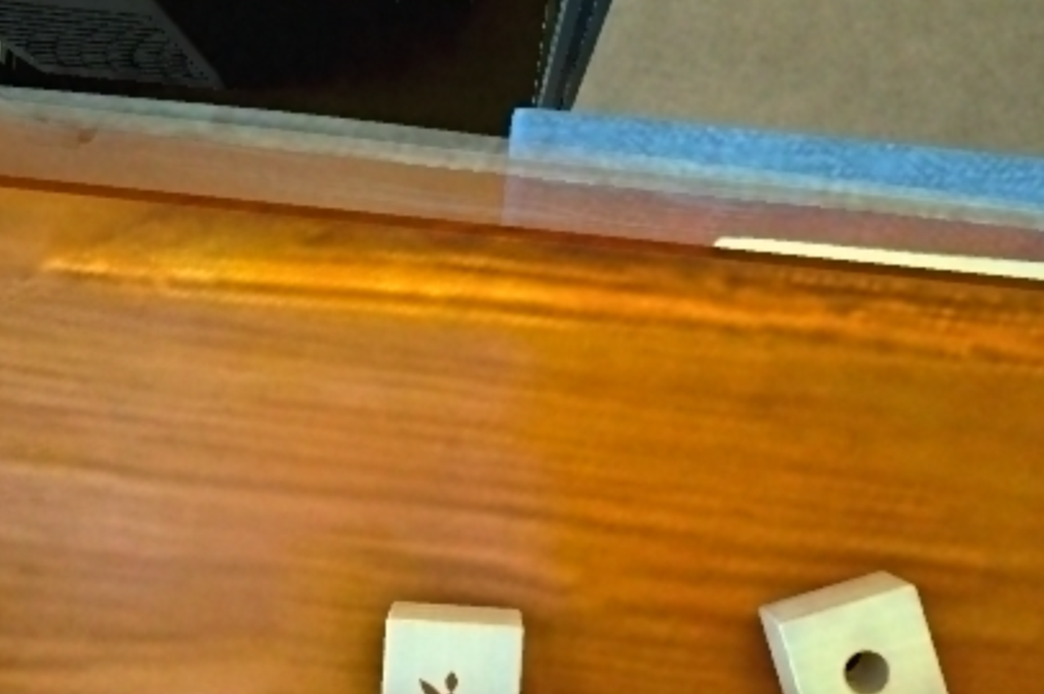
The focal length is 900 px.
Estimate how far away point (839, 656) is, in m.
0.193
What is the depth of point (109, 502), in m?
0.210
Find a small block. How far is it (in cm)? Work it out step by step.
Location: (849, 620)
Endpoints: (782, 684), (930, 640)
Size in pixels = sqrt((930 - 782)^2 + (684 - 640)^2) = 154 px
True size ≈ 3.2 cm
Depth = focal length * true size / size in pixels = 900 * 3.2 / 154 = 18.7 cm
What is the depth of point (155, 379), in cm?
20.9
